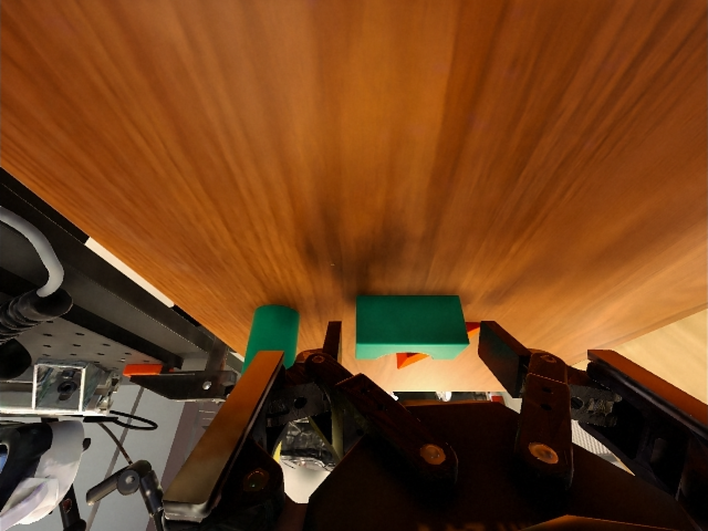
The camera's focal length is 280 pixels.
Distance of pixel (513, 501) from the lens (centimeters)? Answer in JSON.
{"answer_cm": 6.0}
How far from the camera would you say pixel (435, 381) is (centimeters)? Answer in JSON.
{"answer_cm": 36.2}
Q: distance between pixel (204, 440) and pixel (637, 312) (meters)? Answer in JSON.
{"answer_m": 0.249}
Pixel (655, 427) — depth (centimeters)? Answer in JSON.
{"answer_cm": 8.4}
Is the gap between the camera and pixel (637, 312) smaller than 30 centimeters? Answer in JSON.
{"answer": true}
